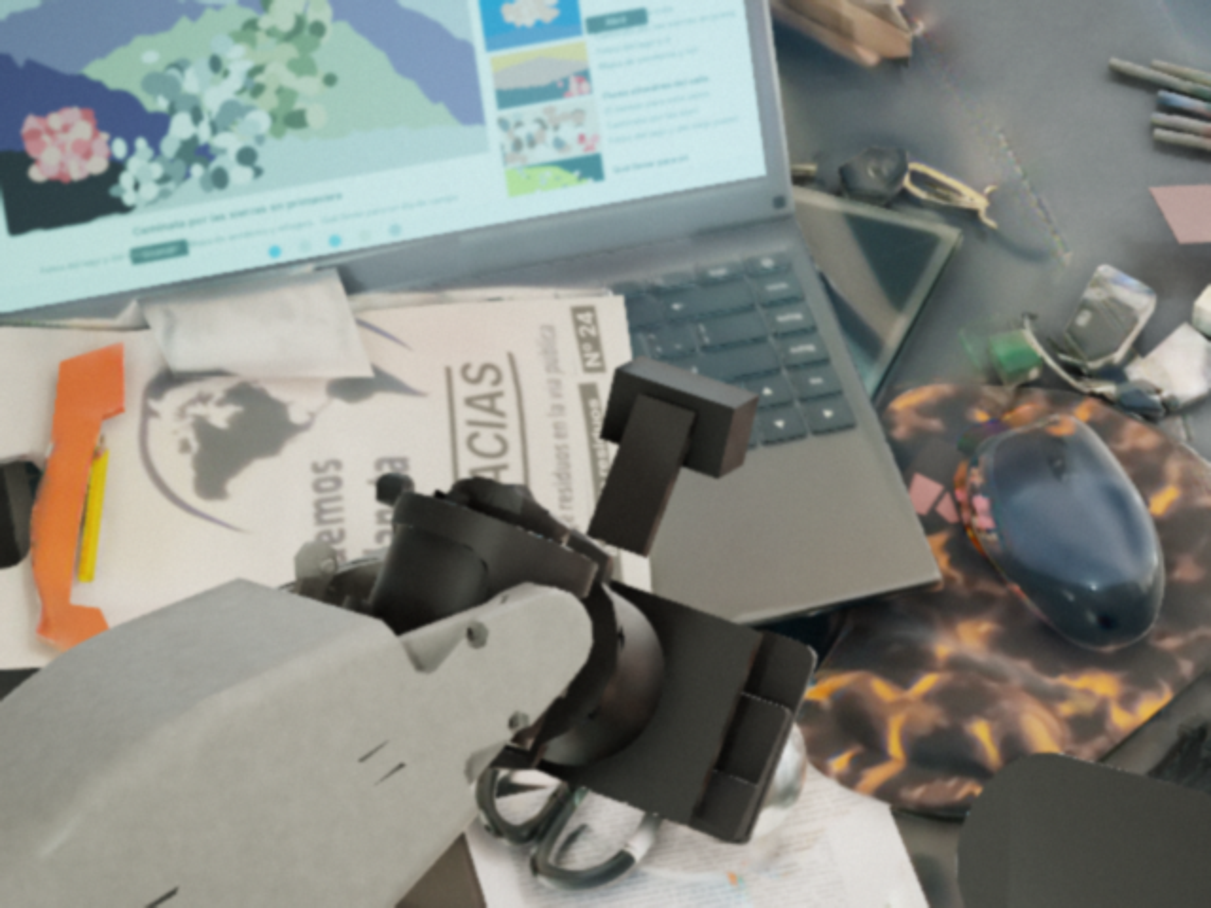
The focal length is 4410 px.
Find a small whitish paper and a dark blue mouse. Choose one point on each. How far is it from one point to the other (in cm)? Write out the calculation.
Small whitish paper: at (263, 345), depth: about 169.1 cm
Dark blue mouse: at (1053, 549), depth: about 162.8 cm
Difference across the image: about 30.6 cm
Depth difference = 169.1 - 162.8 = 6.3 cm
Straight-line distance = sqrt(difference across the image^2 + depth difference^2) = sqrt(30.6^2 + 6.3^2) = 31.2 cm
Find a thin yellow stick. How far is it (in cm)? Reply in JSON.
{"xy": [97, 481], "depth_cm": 164.9}
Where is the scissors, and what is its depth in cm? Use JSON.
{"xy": [596, 876], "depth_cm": 155.1}
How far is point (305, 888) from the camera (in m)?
1.213
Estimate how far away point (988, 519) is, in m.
1.652
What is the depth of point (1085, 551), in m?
1.624
